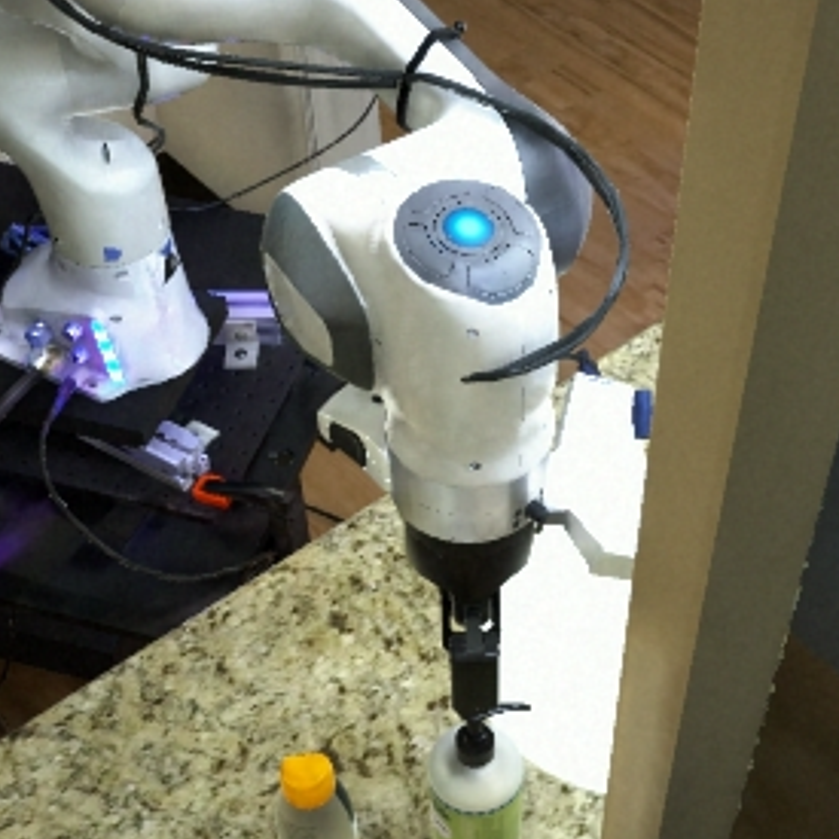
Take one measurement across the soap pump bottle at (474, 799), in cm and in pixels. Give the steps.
True size ≈ 6.3 cm
Endpoints: (430, 799), (521, 799)
Apparent size = 521 − 430 = 91 px
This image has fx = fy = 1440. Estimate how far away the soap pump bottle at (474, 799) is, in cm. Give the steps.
Depth = focal length × true size / apparent size = 1440 × 6.3 / 91 = 99.7 cm
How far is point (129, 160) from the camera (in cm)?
128.2
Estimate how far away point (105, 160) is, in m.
1.271
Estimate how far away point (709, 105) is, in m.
0.285
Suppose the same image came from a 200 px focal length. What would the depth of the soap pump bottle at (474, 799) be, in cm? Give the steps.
Depth = focal length × true size / apparent size = 200 × 6.3 / 91 = 13.8 cm
